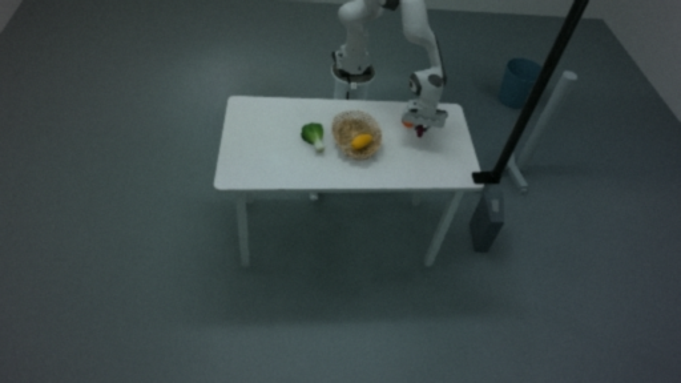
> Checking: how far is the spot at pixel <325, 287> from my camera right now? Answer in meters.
2.70 m.
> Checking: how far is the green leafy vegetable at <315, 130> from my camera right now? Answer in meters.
2.32 m.
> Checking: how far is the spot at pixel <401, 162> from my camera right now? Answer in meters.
2.31 m.
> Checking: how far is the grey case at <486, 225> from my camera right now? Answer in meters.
2.79 m.
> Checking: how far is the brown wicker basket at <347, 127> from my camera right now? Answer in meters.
2.43 m.
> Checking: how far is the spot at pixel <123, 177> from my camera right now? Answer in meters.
3.06 m.
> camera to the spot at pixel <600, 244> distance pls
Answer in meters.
3.09 m.
